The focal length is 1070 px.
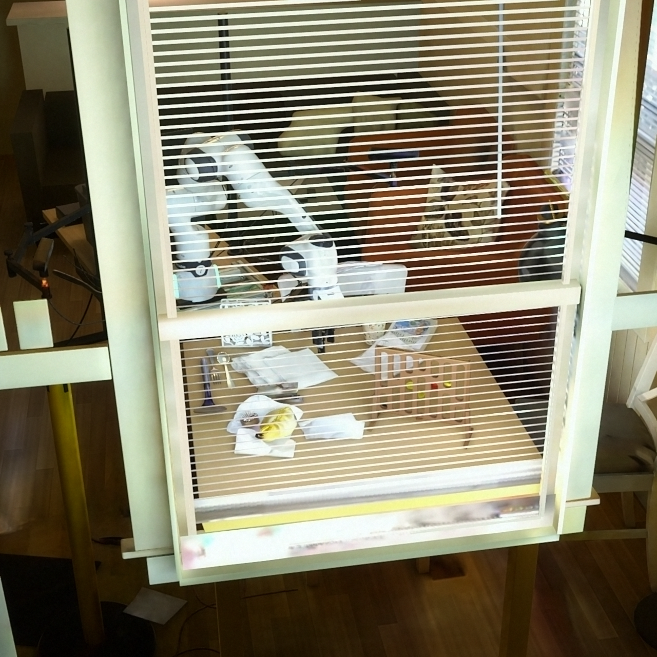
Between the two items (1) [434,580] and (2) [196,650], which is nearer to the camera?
(2) [196,650]

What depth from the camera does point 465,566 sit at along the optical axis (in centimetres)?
354.3

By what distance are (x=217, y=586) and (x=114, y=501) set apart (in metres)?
1.222

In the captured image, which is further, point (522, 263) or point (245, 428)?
point (245, 428)

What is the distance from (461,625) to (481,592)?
169 millimetres

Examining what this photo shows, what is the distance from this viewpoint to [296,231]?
16.334 feet

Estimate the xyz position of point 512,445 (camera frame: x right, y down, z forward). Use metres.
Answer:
(0.495, 0.316, 2.868)

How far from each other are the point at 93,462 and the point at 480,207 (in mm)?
1861

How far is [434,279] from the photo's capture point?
4.097 meters

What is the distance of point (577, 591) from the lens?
3.435 meters

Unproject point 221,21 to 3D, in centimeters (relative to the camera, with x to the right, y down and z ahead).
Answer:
(-35.9, -103.1, 357.5)

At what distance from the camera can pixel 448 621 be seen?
331.9cm

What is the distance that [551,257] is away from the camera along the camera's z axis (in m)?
2.593

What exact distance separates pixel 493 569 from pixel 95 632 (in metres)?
1.295

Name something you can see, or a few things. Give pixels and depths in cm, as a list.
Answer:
- rectangular sheet (168, 605): 337.3 cm

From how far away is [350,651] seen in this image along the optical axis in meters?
3.213

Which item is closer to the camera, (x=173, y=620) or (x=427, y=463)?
(x=427, y=463)

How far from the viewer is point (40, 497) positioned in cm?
389.0
